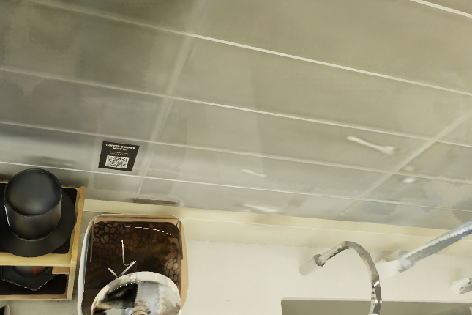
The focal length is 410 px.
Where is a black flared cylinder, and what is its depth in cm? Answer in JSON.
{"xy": [36, 231], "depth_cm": 52.6}
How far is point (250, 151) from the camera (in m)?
0.61
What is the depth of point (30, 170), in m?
0.52
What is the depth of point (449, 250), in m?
1.00
